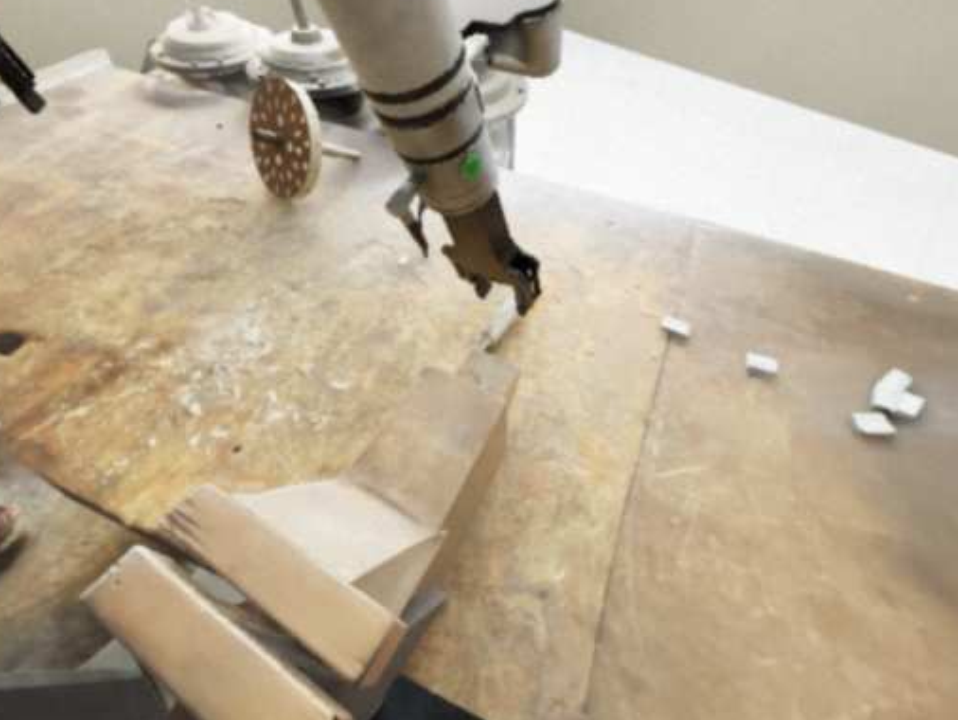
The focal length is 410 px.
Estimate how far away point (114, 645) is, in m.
0.858
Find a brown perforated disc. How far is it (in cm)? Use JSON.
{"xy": [275, 148], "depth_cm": 50.0}
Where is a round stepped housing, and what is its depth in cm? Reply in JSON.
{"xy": [199, 54], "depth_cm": 67.1}
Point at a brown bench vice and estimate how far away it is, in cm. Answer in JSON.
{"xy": [326, 561], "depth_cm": 17.7}
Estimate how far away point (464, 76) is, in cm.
21.2
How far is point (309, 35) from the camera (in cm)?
63.9
